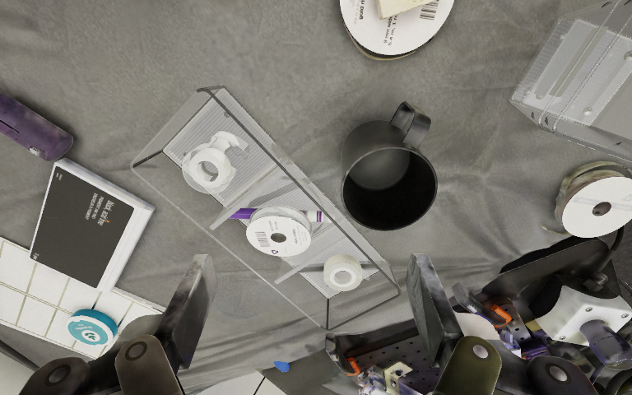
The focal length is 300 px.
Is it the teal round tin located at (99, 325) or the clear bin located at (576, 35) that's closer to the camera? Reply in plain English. The closer one is the clear bin.
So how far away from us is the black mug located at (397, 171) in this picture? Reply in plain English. The black mug located at (397, 171) sits about 321 mm away.
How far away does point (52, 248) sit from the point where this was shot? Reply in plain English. Roughly 425 mm from the viewpoint.
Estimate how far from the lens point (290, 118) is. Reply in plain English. Somewhere near 333 mm.
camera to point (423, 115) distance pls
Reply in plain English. 244 mm or so.
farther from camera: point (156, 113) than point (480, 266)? no
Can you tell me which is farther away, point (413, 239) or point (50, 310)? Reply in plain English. Point (50, 310) is farther.
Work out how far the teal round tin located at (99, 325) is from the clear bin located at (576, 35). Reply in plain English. It's about 711 mm.
